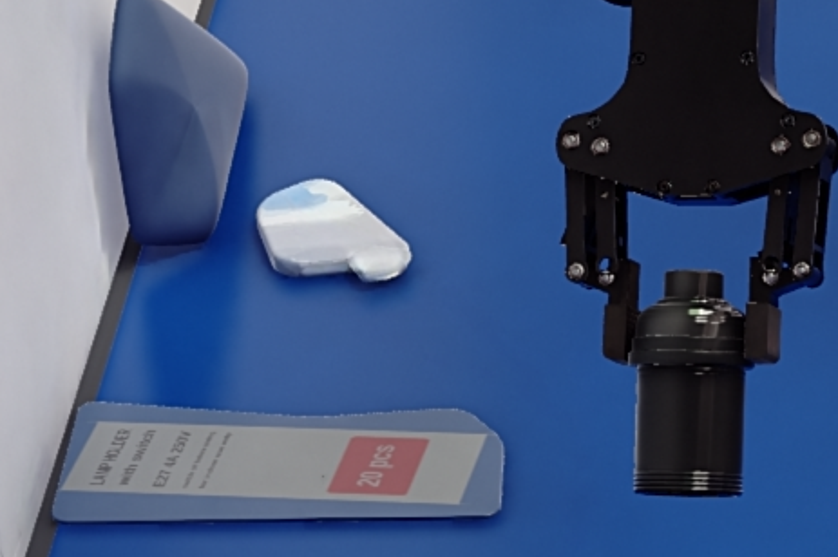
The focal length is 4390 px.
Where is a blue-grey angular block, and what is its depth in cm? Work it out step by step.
Location: (174, 107)
Opposite edges: (178, 11), (178, 245)
Apparent span = 245 − 11 = 234 px
True span ≈ 10.4 cm
Distance from the camera = focal length × true span / apparent span = 4390 × 10.4 / 234 = 195.1 cm
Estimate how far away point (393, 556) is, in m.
1.68
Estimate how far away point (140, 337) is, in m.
1.84
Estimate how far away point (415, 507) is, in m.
1.70
